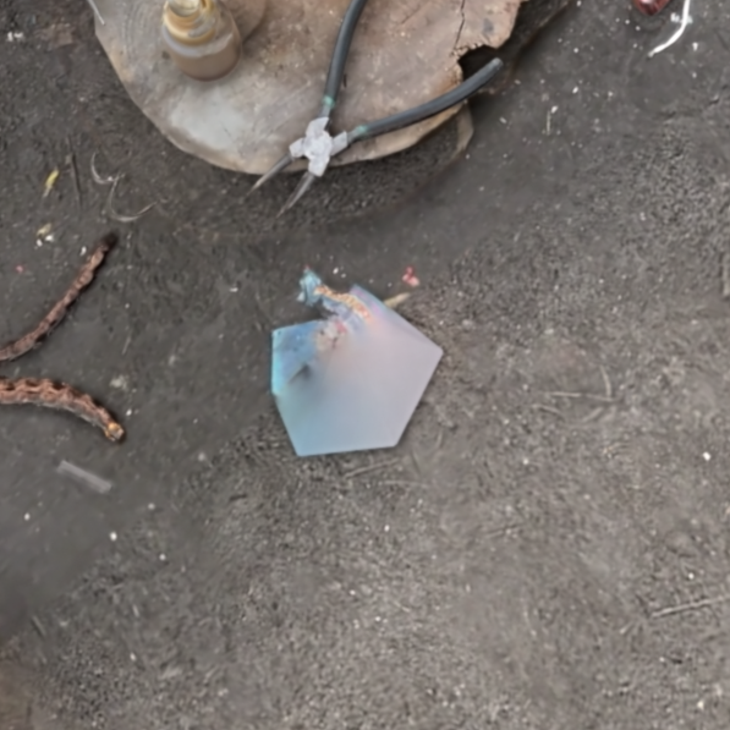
how wide the plastic scrap near (x=334, y=378) is?
Answer: ~0.09 metres
What is the depth value of the dark grey handled pliers near (x=320, y=155)?
Answer: ~1.22 metres
Can you tell how far the plastic scrap near (x=334, y=378) is from the camera?
Answer: ~1.24 metres
